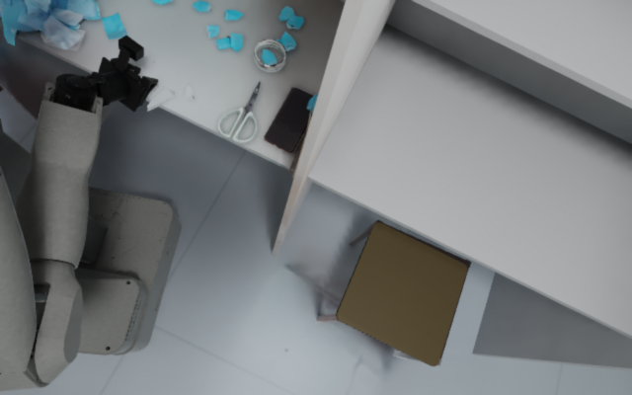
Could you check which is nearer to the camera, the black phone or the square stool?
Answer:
the black phone
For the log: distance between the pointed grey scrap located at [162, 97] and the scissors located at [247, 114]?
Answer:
20.8 cm
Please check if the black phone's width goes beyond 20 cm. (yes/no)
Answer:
no
